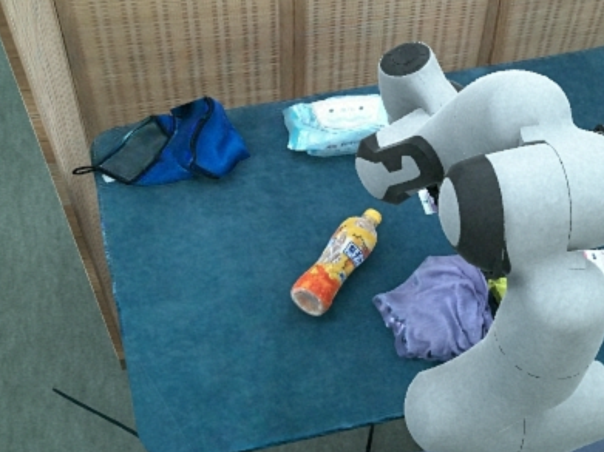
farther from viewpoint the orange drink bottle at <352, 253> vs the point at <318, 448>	The point at <318, 448>.
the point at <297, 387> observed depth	1.6 m.
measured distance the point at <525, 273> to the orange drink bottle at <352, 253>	0.7 m.
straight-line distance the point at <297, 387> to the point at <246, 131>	0.6 m.
